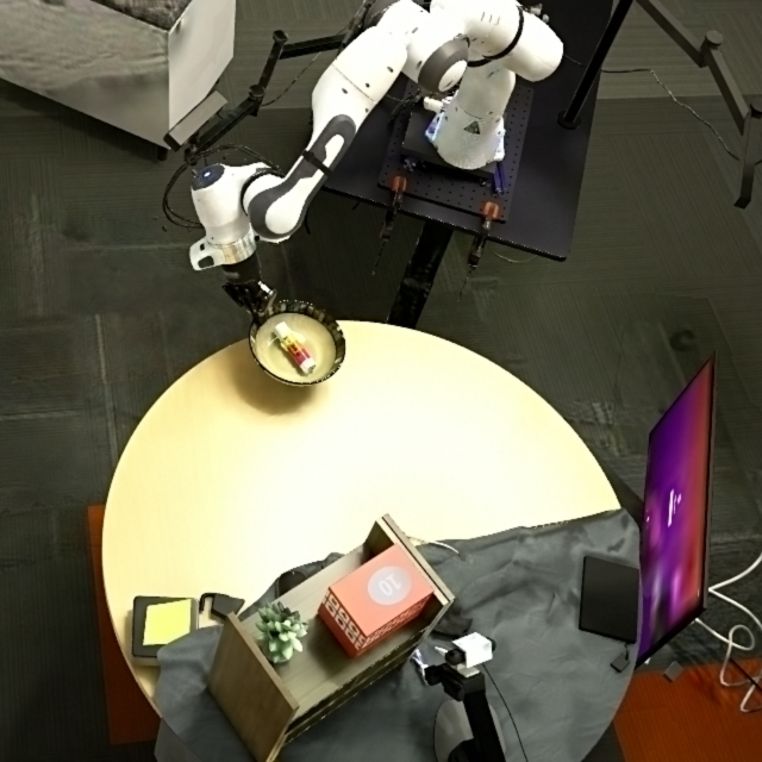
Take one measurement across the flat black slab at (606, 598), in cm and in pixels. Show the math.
Real size ≈ 11.1 cm
Opposite edges: (581, 597), (638, 601)
Size in the image = √((638 − 581)² + (601 − 597)²) = 57 px
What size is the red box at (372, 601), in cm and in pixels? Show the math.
Real size ≈ 16.8 cm
Opposite edges: (331, 630), (418, 570)
Size in the image = √((418 − 331)² + (630 − 570)²) = 106 px
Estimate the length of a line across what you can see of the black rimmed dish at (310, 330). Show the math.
Real size ≈ 19.7 cm
Opposite edges: (249, 342), (344, 342)
Size in the image = 344 − 249 = 95 px
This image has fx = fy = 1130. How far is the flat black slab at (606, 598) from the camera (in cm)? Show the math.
Depth = focal length × real size / size in the image = 1130 × 11.1 / 57 = 220.1 cm
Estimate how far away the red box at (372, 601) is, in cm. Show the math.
Depth = focal length × real size / size in the image = 1130 × 16.8 / 106 = 179.1 cm
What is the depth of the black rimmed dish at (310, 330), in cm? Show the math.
Depth = focal length × real size / size in the image = 1130 × 19.7 / 95 = 234.3 cm
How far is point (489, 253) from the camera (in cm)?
354.7
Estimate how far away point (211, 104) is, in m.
2.315
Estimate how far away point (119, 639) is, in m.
2.014
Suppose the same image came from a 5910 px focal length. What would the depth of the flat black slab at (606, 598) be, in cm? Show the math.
Depth = focal length × real size / size in the image = 5910 × 11.1 / 57 = 1150.9 cm
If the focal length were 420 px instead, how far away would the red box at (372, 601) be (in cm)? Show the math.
Depth = focal length × real size / size in the image = 420 × 16.8 / 106 = 66.6 cm
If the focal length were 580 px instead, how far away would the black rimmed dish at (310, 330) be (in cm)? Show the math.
Depth = focal length × real size / size in the image = 580 × 19.7 / 95 = 120.3 cm
